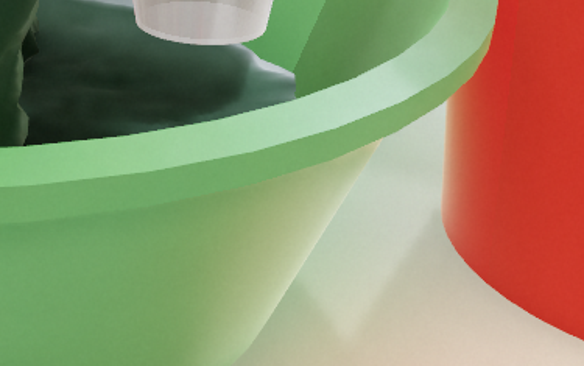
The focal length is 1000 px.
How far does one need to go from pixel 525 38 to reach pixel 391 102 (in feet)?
0.374

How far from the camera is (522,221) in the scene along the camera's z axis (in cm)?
35.9

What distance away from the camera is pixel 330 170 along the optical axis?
0.264m

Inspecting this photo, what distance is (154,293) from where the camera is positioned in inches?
9.81

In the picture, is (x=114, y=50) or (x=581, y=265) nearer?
(x=581, y=265)

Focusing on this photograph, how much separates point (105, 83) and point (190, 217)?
5.63 inches

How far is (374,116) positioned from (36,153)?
77 millimetres

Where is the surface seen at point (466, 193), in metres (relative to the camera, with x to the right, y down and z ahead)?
(0.067, 0.004, 0.386)

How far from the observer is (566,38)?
1.040 feet

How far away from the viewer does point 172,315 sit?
0.263 metres

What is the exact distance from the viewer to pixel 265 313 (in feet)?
1.057

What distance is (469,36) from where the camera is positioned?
27.5cm

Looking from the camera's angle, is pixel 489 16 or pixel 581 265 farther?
pixel 581 265

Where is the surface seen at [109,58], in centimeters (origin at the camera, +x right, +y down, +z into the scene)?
(-6.9, -4.7, 38.0)

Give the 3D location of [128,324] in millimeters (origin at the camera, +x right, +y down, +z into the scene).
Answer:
(-42, 36, 254)

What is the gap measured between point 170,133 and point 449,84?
0.081 meters

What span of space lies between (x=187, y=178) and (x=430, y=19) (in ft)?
0.465

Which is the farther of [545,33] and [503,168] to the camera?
[503,168]

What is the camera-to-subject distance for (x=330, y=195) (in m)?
0.281

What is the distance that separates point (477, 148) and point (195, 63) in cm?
11.1

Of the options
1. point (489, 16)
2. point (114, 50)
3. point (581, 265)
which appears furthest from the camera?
point (114, 50)

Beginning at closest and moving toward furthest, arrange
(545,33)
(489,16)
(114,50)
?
(489,16)
(545,33)
(114,50)

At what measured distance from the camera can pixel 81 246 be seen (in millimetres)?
222
